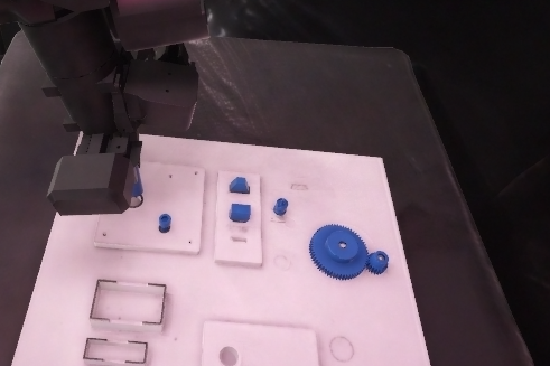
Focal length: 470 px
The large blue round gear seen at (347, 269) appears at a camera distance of 0.485 m.
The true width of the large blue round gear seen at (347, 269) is 0.062 m.
